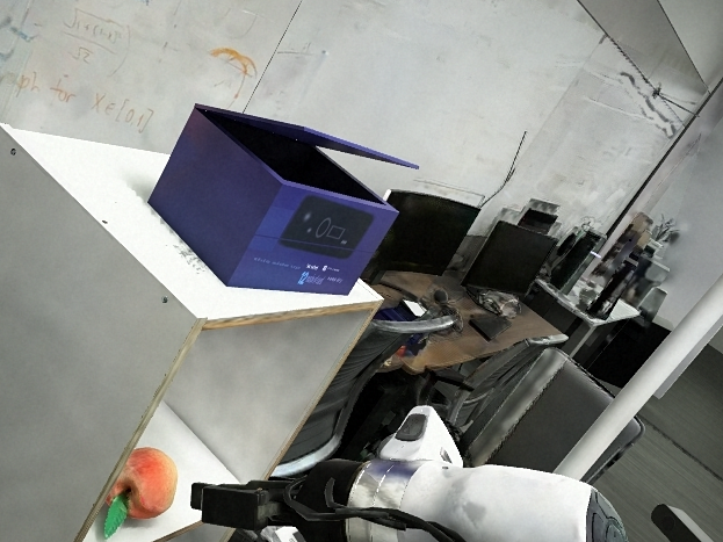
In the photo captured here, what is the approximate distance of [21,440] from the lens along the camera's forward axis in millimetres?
657

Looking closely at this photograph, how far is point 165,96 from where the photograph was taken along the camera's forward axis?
190.8cm

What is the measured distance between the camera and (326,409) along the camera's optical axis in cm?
223.1

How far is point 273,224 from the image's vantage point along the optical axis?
0.626 m

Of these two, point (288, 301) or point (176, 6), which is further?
point (176, 6)

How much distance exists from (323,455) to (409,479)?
178.5cm

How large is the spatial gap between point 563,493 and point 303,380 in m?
0.447

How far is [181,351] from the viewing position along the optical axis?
56.7 cm

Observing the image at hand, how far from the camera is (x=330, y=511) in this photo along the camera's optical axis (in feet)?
1.815

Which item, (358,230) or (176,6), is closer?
(358,230)

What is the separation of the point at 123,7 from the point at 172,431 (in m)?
1.118

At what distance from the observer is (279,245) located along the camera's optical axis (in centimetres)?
64.8

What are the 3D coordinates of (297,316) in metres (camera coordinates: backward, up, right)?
(-0.686, -0.042, -0.059)

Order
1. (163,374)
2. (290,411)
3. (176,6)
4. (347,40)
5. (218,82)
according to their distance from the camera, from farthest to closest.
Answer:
(347,40) → (218,82) → (176,6) → (290,411) → (163,374)

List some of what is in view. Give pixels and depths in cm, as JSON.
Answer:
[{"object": "purple-blue box", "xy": [251, 223], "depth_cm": 62.1}]

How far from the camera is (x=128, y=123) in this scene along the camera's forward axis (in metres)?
1.870

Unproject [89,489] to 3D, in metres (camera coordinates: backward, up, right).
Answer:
(-0.614, -0.183, -0.228)

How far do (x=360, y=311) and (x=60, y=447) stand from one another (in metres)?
0.342
